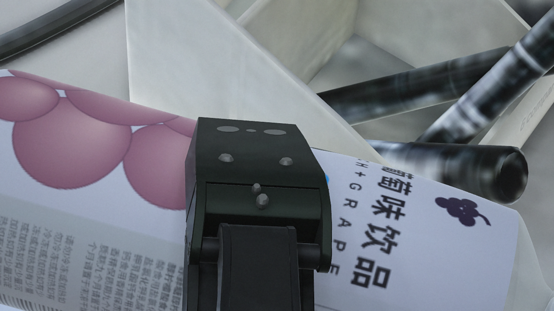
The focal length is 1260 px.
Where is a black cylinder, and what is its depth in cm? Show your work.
Pixel: (492, 99)
Edge pixels: (484, 74), (511, 103)
Size in pixels = sqrt((511 - 484)**2 + (103 - 74)**2) = 40 px
Real size ~ 1.6 cm
Distance = focal length * real size / size in pixels = 1260 * 1.6 / 40 = 50.4 cm
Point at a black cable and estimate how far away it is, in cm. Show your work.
Pixel: (71, 12)
Edge pixels: (50, 11), (60, 32)
Size in pixels = sqrt((60 - 50)**2 + (32 - 11)**2) = 23 px
Real size ~ 1.1 cm
Distance = focal length * real size / size in pixels = 1260 * 1.1 / 23 = 60.3 cm
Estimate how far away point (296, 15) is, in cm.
54.3
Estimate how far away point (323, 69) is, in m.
0.611
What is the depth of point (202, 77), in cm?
53.6
